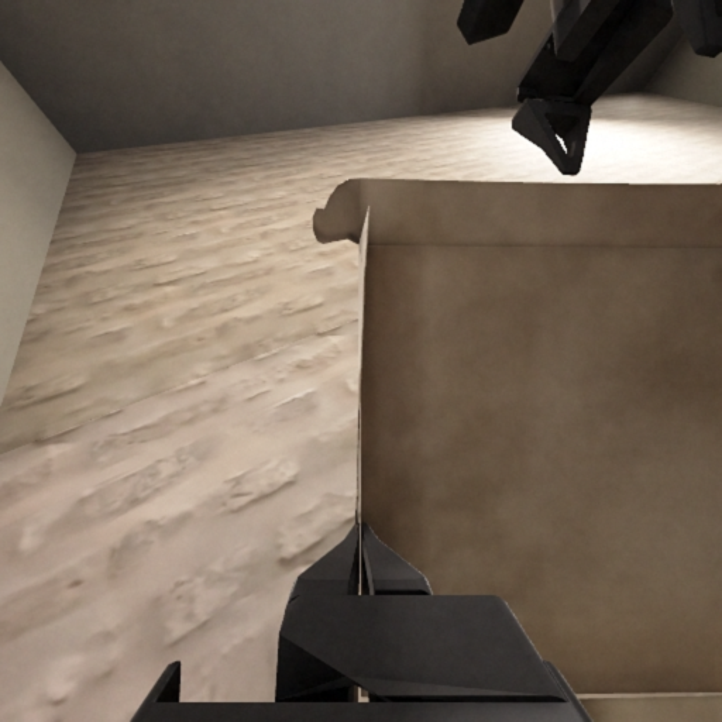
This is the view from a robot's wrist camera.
(1) Along the viewing direction, how far away is the surface at 481,0? Answer in mm. Number only.
Solution: 150
(2) is the surface at 161,605 closer than 100 mm to the camera
Answer yes or no.
Solution: No
(3) What's the camera depth reading for the surface at 241,31? Answer in mm. Number only.
Solution: 935
(4) Length of the straight line joining the surface at 481,0 and the surface at 241,31? Answer in mm. Number only.
Solution: 1535
(5) How much distance separates the camera from the surface at 310,95? Answer in mm. Number only.
Solution: 1171
(6) What's the extra depth of the surface at 401,151 beyond the surface at 247,473? Answer in mm. Number only.
Solution: 770
